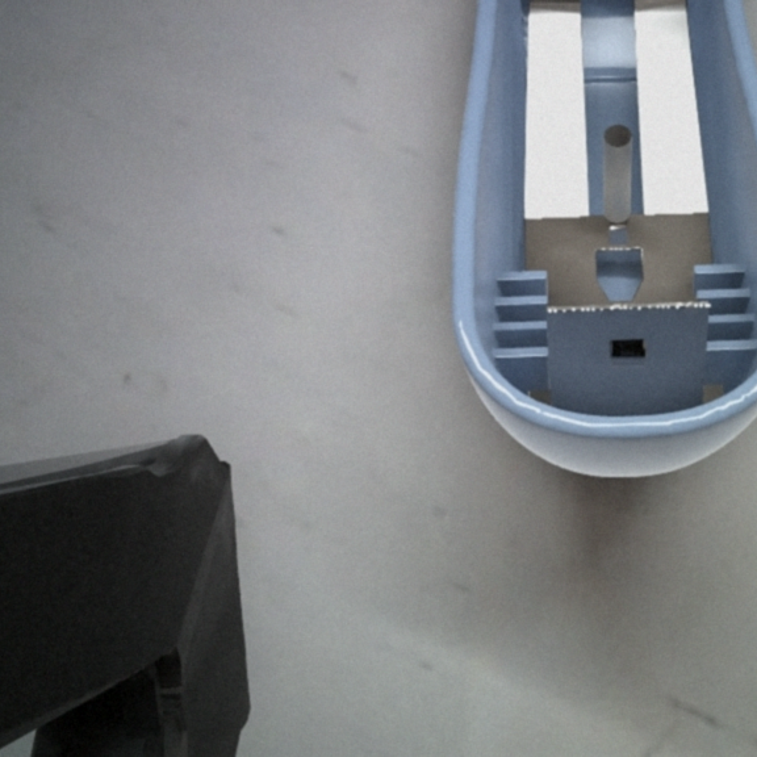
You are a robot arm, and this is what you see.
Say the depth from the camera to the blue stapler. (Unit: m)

About 0.136m from the camera.

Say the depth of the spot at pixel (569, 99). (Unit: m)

About 0.141m from the camera.

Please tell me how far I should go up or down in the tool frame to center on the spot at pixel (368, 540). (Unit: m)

Shift 0.030m down.

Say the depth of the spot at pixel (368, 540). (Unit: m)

About 0.156m from the camera.

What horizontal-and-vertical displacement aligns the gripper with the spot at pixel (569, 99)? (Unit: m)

You'd go 0.005m to the left and 0.014m up.

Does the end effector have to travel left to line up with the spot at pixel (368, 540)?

Yes

